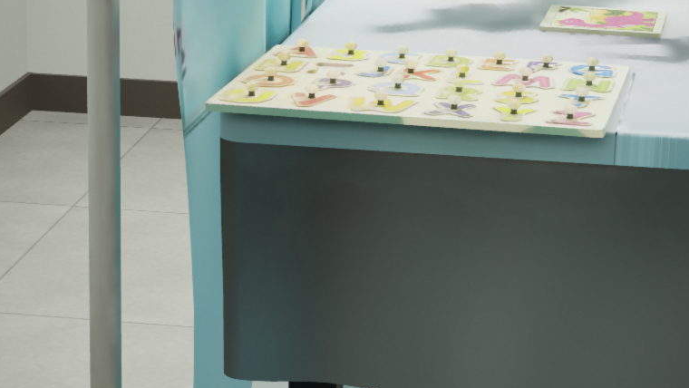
Between point (418, 189) and point (147, 368), the object deeper in the scene is point (147, 368).
The actual distance between point (418, 189) and point (56, 350) is close to 5.7ft.
Relative to the camera, point (562, 181) sits at a depth of 5.1ft.
The direct distance between point (599, 322) and point (400, 171) works out to 0.6ft.
In this photo, of point (56, 350) and point (400, 171), the more distant one is point (56, 350).
